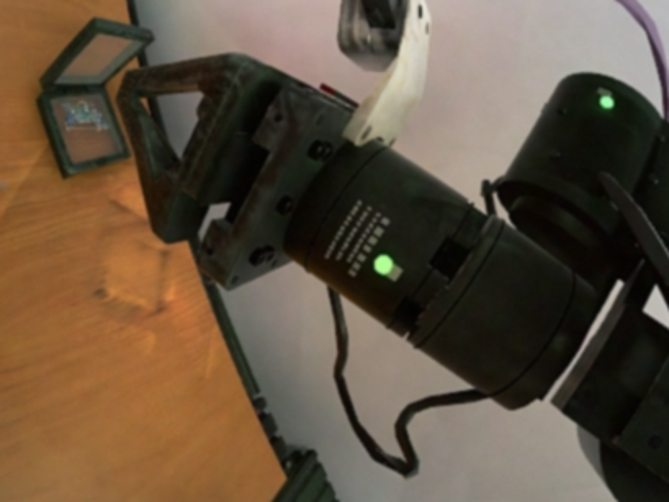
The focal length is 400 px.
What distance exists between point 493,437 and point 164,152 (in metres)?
0.371

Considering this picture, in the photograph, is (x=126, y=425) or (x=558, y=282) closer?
(x=558, y=282)

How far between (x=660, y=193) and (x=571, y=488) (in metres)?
0.371

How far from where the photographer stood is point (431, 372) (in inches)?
13.99

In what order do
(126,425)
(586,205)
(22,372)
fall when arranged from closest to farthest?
(586,205) → (22,372) → (126,425)

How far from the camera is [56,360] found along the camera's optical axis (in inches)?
8.06

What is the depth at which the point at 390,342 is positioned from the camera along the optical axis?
0.364 metres

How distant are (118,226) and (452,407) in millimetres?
335

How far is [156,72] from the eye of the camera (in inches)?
5.32

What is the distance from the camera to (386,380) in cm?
37.3

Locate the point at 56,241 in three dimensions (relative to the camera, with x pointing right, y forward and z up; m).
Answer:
(-0.188, 0.228, 0.008)

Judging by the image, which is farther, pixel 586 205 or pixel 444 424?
pixel 444 424

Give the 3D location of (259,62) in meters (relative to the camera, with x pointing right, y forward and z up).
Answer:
(-0.022, 0.107, 0.054)

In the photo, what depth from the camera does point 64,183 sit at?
9.59 inches

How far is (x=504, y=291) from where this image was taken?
11.5 centimetres

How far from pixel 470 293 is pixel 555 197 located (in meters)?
0.045

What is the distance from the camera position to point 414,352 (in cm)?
35.8

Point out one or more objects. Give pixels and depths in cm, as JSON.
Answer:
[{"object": "dark green box", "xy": [95, 53], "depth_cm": 23.0}, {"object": "brooch", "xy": [77, 115], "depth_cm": 25.1}]
